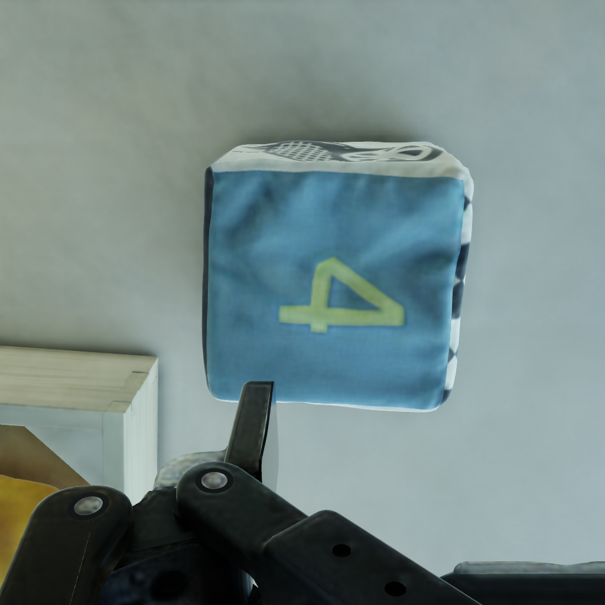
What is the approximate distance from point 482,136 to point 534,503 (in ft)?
0.564

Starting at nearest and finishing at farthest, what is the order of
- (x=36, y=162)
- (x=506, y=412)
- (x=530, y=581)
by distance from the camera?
(x=530, y=581)
(x=36, y=162)
(x=506, y=412)

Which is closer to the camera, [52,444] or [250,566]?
[250,566]

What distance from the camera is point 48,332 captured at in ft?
1.010

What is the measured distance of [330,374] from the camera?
221 mm

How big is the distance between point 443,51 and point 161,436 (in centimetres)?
20.5

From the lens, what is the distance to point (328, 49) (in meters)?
0.271

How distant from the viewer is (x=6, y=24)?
10.67 inches

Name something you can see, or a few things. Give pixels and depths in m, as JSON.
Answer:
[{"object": "fabric cube", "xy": [316, 273], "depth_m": 0.214}]

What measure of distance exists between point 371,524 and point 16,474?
0.167 m

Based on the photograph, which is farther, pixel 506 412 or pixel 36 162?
pixel 506 412

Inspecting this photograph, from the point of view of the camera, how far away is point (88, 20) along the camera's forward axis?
0.886 feet

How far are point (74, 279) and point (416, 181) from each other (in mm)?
165

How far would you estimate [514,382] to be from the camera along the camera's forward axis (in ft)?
1.019

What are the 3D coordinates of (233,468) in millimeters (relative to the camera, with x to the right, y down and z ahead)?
(-11, 27, 113)

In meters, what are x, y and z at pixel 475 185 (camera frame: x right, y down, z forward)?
(0.071, -0.048, 0.286)

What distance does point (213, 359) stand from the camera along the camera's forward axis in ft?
0.727

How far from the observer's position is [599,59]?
0.271 meters
